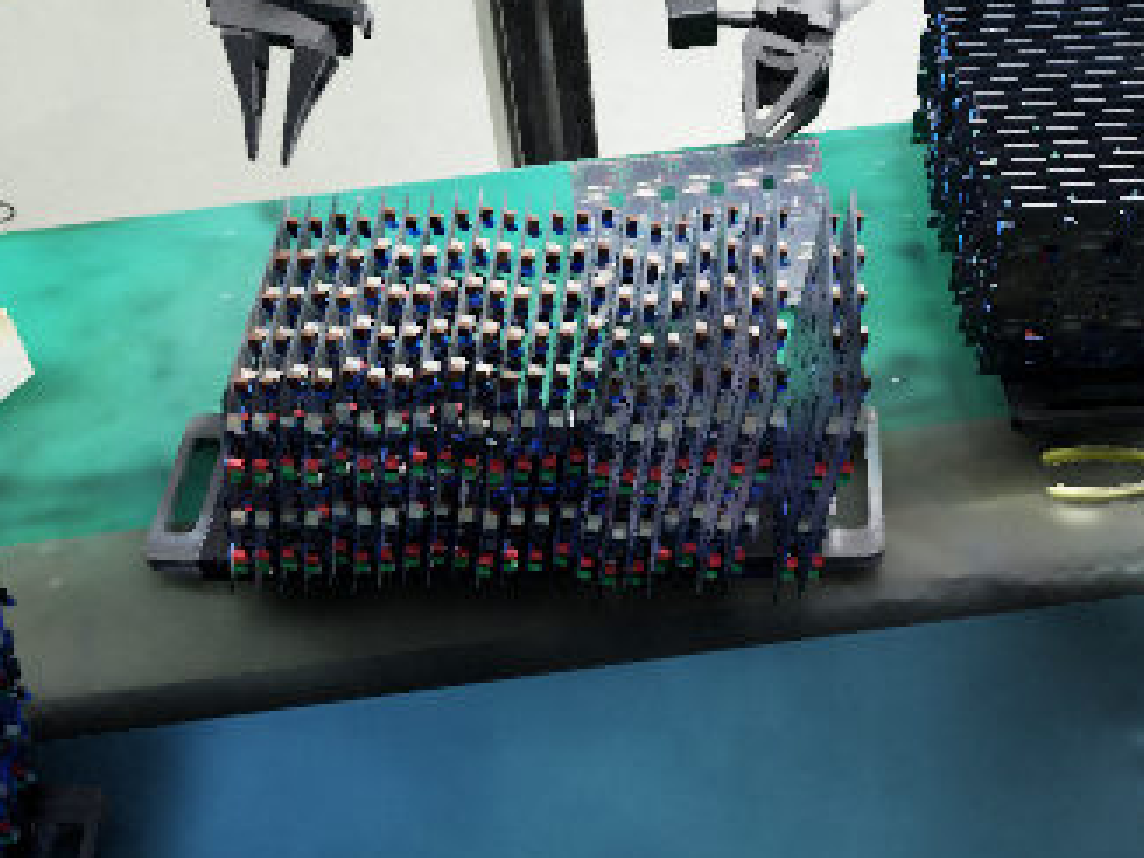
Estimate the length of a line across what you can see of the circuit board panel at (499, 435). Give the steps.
Real span ≈ 24.3 cm
Opposite edges: (476, 584), (534, 217)
Span in the image = √((534 - 476)² + (584 - 217)²) = 372 px
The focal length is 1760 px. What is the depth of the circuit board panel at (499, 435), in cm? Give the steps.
Distance = focal length × real span / span in the image = 1760 × 24.3 / 372 = 115.0 cm
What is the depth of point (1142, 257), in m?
1.140
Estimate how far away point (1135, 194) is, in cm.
111.5
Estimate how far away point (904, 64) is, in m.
2.871
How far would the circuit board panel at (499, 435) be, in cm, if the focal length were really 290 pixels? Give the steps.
Distance = focal length × real span / span in the image = 290 × 24.3 / 372 = 18.9 cm
